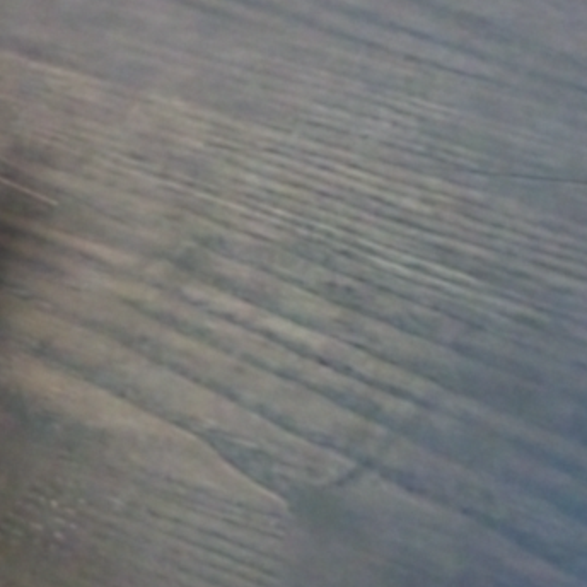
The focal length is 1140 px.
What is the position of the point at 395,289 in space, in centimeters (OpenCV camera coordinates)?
(3.1, -0.1, 34.3)

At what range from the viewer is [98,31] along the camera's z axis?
0.434 m

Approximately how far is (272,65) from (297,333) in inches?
5.01

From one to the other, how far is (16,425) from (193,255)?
78 millimetres

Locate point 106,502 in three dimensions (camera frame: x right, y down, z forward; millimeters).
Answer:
(-49, 54, 295)

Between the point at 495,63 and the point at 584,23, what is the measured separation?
0.142ft

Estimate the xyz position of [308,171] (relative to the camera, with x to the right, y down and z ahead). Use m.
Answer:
(0.005, -0.040, 0.380)

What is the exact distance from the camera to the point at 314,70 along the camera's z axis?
1.364 feet

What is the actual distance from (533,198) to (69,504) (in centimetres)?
17.6

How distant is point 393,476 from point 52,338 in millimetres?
109

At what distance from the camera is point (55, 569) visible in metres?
0.282

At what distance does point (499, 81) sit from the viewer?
0.410m

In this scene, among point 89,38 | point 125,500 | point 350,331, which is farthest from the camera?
point 89,38

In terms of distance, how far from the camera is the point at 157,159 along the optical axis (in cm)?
38.5

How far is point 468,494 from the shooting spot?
0.294m

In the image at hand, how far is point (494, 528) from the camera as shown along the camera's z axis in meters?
0.287

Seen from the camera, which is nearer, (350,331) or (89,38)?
(350,331)

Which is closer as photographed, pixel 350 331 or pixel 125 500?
pixel 125 500

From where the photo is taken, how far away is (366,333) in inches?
13.06

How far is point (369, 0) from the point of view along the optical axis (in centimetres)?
44.4

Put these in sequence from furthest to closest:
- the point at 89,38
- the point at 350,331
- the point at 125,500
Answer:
the point at 89,38 → the point at 350,331 → the point at 125,500

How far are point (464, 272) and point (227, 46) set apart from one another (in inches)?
5.43
